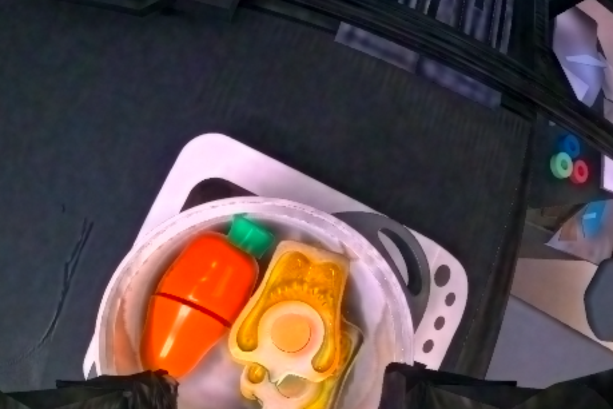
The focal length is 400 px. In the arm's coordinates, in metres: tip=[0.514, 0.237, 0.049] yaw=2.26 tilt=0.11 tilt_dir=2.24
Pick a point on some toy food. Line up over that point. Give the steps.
Toy food: pixel (303, 281)
Where the gripper would land: (267, 345)
Offset right in the picture: about 0.015 m
Offset up in the picture: about 0.025 m
Picture right, in the arm's axes = (cos(yaw), sin(yaw)) = (cos(2.26), sin(2.26)) = (-0.636, 0.772)
Picture up, in the arm's axes = (-sin(yaw), cos(yaw)) = (-0.772, -0.636)
Move = offset right * picture right + offset up * picture up = 0.015 * (-0.636, 0.772) + 0.025 * (-0.772, -0.636) = (-0.029, -0.004) m
Goal = tip + move = (0.514, 0.237) + (-0.029, -0.004) = (0.485, 0.233) m
Length of the move = sqrt((-0.029)^2 + (-0.004)^2) = 0.029 m
Lined up before moving (within 0.02 m)? 0.029 >= 0.02, so no
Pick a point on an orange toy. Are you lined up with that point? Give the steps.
Orange toy: pixel (174, 340)
Where the gripper would land: (267, 345)
Offset right in the picture: about -0.038 m
Offset up in the picture: about 0.001 m
Picture right, in the arm's axes = (cos(yaw), sin(yaw)) = (cos(2.26), sin(2.26)) = (-0.636, 0.772)
Picture up, in the arm's axes = (-sin(yaw), cos(yaw)) = (-0.772, -0.636)
Move = offset right * picture right + offset up * picture up = -0.038 * (-0.636, 0.772) + 0.001 * (-0.772, -0.636) = (0.023, -0.030) m
Goal = tip + move = (0.514, 0.237) + (0.023, -0.030) = (0.537, 0.207) m
Length of the move = sqrt(0.023^2 + (-0.030)^2) = 0.038 m
Lined up (within 0.02 m)? 0.038 >= 0.02, so no
